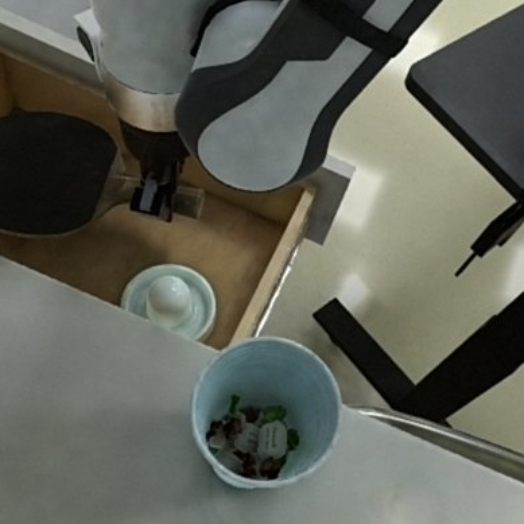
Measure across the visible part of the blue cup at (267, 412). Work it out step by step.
Physical size ≈ 9.5 cm
Edges: (190, 412), (341, 412)
Size in the image = 341 - 190 = 151 px
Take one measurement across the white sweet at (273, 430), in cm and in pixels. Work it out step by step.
Physical size ≈ 5.4 cm
Edges: (269, 478), (276, 405)
Size in the image = √((276 - 269)² + (478 - 405)²) = 73 px
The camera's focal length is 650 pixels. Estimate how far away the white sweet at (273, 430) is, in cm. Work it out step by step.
Depth = focal length · physical size / size in the image = 650 · 5.4 / 73 = 48.1 cm
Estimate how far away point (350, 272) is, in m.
1.60
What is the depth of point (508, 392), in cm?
155.8
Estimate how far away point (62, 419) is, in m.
0.49
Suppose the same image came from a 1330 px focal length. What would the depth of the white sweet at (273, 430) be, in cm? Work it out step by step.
Depth = focal length · physical size / size in the image = 1330 · 5.4 / 73 = 98.4 cm
